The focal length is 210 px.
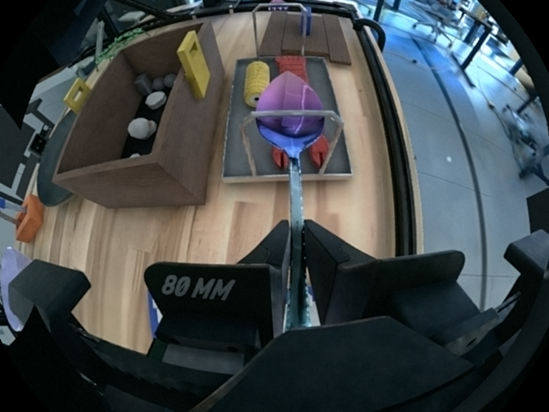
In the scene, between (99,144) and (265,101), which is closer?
(265,101)

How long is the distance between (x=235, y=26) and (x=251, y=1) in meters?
0.15

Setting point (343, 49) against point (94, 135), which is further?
point (343, 49)

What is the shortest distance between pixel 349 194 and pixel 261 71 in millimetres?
188

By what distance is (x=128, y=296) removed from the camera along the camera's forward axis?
0.662 ft

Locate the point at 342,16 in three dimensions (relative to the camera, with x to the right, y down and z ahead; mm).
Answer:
(174, -483, 362)

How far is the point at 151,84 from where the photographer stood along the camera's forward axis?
0.915 ft

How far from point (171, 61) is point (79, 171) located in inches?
8.93

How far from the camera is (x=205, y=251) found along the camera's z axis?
8.52 inches

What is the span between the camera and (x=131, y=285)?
0.676 feet

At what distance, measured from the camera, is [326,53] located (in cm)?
29.0

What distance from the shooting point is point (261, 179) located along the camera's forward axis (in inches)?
8.60

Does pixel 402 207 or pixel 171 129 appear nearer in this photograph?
pixel 171 129

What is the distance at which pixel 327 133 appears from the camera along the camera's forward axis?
23.5cm

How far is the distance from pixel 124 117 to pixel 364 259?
0.36 meters

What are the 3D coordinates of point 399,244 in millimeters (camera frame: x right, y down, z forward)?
(140, 43, 203)

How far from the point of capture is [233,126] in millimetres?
241

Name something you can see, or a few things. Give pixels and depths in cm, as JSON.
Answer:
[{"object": "green plant", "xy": [96, 60], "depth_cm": 32.2}, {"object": "box", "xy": [147, 184], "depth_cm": 16.4}, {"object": "orange-brown block", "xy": [37, 212], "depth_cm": 22.5}]
